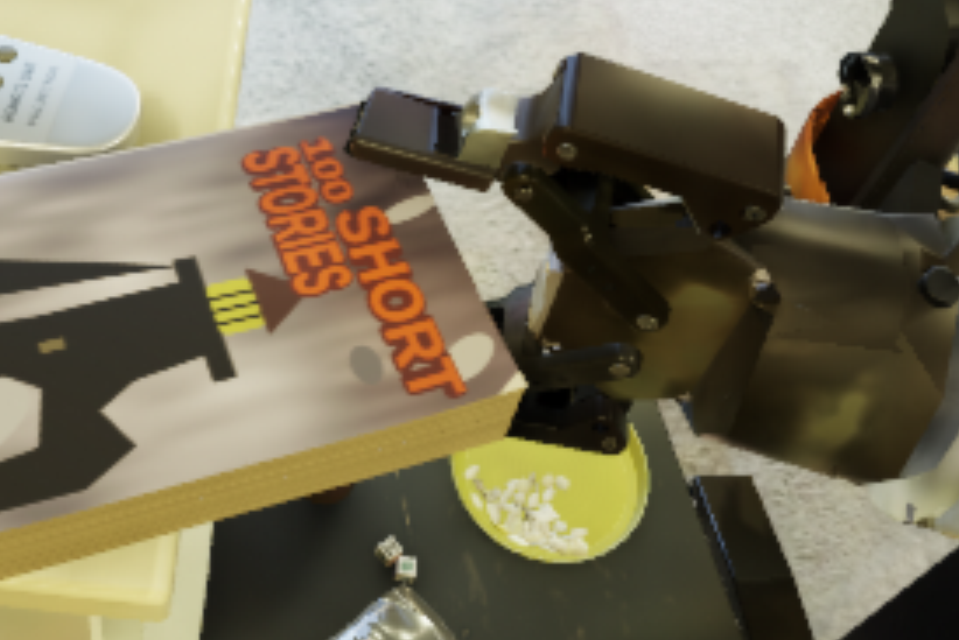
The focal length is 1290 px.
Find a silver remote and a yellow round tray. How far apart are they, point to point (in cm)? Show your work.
Silver remote: at (8, 124), depth: about 36.7 cm
Yellow round tray: at (607, 515), depth: about 115.8 cm
Difference across the image: about 44.3 cm
Depth difference = 115.8 - 36.7 = 79.1 cm
Straight-line distance = sqrt(difference across the image^2 + depth difference^2) = sqrt(44.3^2 + 79.1^2) = 90.7 cm
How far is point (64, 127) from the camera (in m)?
0.369
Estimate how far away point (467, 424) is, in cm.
33.7
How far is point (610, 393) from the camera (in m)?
0.392
